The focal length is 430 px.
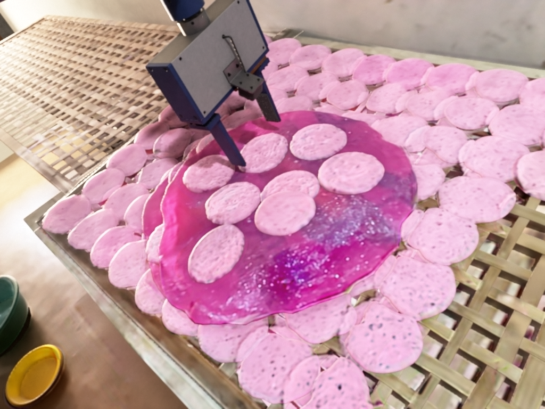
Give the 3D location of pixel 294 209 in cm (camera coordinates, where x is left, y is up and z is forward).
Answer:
(-2.7, -0.6, 53.5)

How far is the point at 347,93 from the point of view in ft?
2.41

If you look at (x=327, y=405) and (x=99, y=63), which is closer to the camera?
(x=327, y=405)

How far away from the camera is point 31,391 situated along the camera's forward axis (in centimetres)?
167.1

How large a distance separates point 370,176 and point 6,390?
1.75 metres

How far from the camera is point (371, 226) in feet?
1.67

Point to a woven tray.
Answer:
(35, 68)

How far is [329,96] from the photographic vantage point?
29.34 inches

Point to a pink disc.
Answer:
(259, 157)

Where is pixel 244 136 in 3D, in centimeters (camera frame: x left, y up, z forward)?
(4.6, 11.1, 70.4)

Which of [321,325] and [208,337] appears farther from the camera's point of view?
[208,337]

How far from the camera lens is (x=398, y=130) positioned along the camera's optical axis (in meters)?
0.63

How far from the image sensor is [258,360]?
1.486 ft

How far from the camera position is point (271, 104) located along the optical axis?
630mm

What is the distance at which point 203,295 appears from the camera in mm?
510

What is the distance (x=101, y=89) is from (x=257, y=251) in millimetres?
913

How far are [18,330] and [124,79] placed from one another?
4.204 feet

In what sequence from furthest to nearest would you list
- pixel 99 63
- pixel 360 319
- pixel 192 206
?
pixel 99 63 → pixel 192 206 → pixel 360 319

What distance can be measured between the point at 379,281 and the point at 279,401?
0.16 meters
